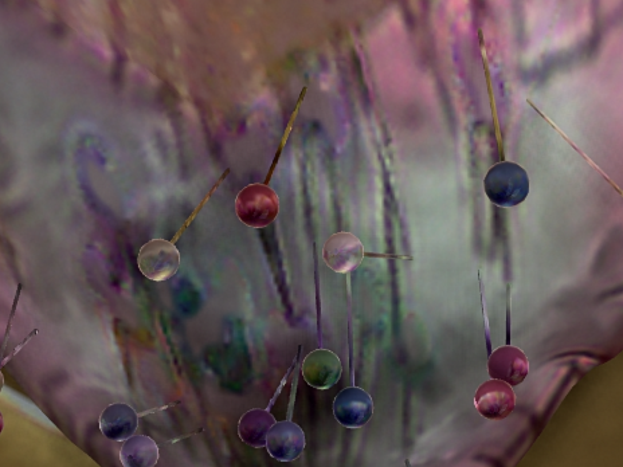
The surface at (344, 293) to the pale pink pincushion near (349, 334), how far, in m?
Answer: 0.008m.
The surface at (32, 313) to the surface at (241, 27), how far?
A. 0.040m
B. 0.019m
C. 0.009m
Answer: A. 0.040m
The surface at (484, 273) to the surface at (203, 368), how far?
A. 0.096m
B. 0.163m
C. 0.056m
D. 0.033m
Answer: D. 0.033m
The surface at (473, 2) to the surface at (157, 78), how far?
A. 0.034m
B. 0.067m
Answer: A. 0.034m
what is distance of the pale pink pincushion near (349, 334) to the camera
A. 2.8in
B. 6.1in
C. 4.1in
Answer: B. 6.1in
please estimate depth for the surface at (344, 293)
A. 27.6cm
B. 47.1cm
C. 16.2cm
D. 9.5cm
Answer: C. 16.2cm
